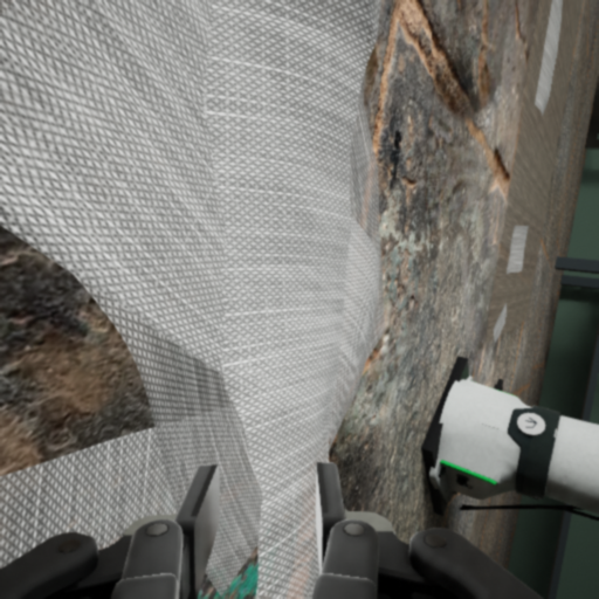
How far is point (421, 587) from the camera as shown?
99 millimetres

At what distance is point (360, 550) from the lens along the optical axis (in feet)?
0.34

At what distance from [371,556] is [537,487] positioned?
1.945ft

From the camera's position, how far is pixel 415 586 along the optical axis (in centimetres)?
9.9

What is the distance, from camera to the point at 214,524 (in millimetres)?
146

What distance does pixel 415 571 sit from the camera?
0.334ft

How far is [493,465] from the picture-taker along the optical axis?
23.73 inches

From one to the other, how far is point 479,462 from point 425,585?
577 millimetres

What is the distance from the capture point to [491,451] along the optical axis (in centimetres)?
60.4

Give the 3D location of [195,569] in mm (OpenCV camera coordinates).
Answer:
(-27, 71, 119)

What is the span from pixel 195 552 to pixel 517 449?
22.88 inches

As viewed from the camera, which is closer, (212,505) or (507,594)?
(507,594)

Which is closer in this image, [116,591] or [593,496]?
[116,591]

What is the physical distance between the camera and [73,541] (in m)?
0.10

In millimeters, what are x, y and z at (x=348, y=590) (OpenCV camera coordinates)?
(9, 54, 84)

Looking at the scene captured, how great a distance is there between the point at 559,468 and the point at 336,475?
1.801ft

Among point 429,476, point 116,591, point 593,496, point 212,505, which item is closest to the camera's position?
point 116,591
